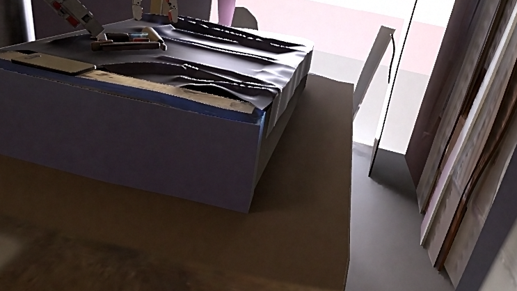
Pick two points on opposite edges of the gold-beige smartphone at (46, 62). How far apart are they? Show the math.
Actual span ≈ 17.4 cm
Edge pixels: (18, 56), (88, 71)
Span in pixels = sqrt((88 - 18)^2 + (71 - 56)^2) = 72 px
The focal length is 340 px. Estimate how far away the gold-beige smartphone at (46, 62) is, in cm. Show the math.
Distance = focal length * actual span / span in pixels = 340 * 17.4 / 72 = 82.2 cm
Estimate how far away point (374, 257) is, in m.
1.919
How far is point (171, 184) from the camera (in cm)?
83.0
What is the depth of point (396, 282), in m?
1.788
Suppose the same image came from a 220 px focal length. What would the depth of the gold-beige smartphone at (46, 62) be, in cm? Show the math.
Distance = focal length * actual span / span in pixels = 220 * 17.4 / 72 = 53.2 cm
